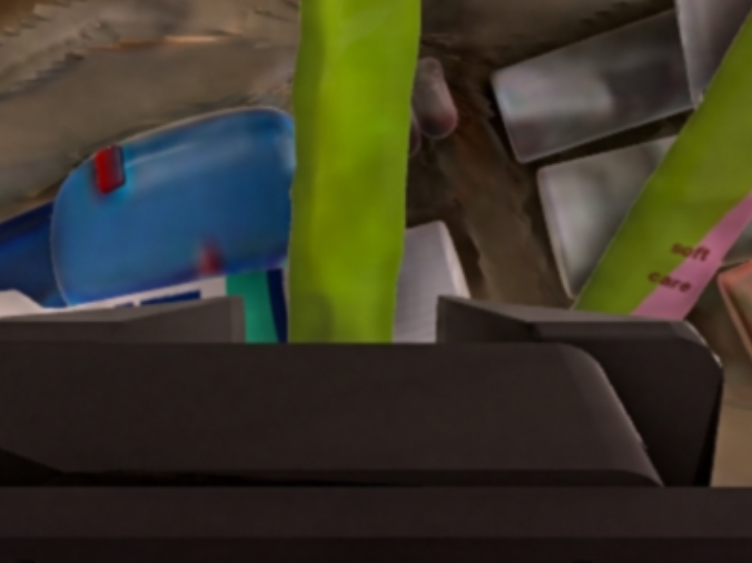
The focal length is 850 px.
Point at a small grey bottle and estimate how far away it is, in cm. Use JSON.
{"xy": [636, 88], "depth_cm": 19.8}
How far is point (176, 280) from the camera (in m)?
0.217
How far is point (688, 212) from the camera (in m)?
0.176
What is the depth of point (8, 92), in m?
0.199
